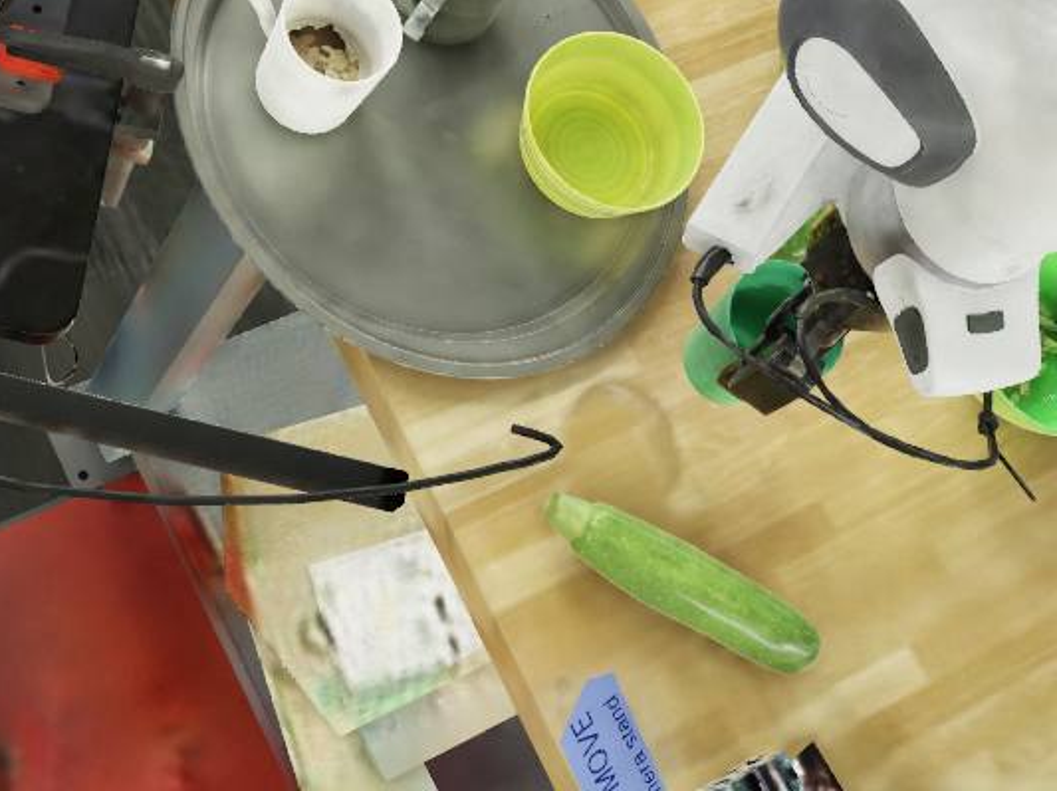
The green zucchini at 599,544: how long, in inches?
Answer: 7.5
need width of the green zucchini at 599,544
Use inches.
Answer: 1.7
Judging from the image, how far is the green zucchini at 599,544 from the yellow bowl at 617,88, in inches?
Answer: 12.2
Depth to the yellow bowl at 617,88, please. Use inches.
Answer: 49.5
